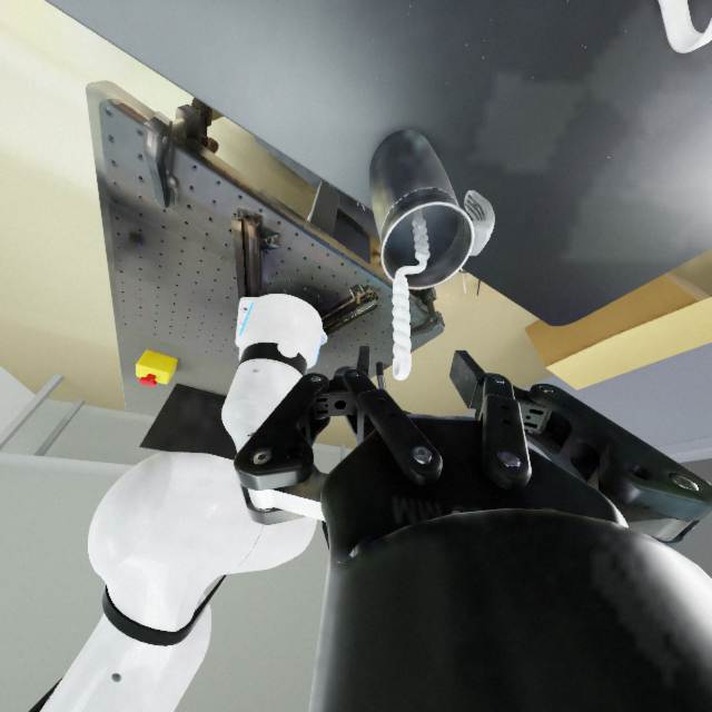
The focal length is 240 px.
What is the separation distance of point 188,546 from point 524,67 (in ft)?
2.017

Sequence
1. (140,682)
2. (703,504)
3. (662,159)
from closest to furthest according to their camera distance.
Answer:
(703,504) < (140,682) < (662,159)

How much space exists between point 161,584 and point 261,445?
0.243 metres

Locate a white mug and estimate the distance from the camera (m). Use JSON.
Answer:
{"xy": [683, 26], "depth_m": 0.218}

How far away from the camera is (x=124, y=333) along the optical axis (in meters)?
0.629

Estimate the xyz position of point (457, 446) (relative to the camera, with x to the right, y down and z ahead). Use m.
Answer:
(0.035, 0.031, 0.081)

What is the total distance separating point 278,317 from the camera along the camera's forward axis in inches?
16.18

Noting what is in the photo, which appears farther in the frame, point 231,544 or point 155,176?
point 155,176

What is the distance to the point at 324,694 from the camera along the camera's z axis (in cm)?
3.4

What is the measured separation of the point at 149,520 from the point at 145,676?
14.8 centimetres

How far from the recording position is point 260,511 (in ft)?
0.254

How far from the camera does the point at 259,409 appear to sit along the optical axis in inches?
12.53

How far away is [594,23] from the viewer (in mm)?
253

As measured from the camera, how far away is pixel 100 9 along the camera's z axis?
250 mm

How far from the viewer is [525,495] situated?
6.6 cm

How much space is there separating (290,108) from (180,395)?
0.867 metres

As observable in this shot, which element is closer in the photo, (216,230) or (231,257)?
(216,230)

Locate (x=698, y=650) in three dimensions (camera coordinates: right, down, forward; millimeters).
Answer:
(35, 30, 24)
